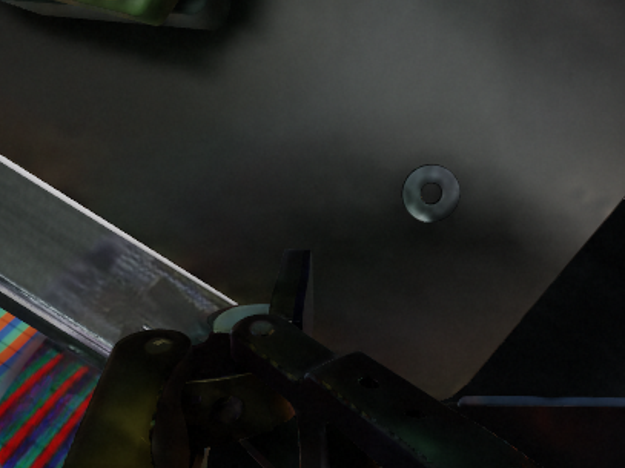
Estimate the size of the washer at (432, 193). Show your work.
Physical size: about 1.9 cm
Edges: (401, 193), (460, 193)
Size in the image = 460 - 401 = 59 px
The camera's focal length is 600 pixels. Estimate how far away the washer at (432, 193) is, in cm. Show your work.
Distance from the camera = focal length * physical size / size in the image = 600 * 1.9 / 59 = 19.3 cm
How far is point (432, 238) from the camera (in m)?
0.203
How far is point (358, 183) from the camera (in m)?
0.199
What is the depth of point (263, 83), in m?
0.192
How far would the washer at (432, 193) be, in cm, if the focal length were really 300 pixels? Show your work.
Distance from the camera = focal length * physical size / size in the image = 300 * 1.9 / 59 = 9.7 cm
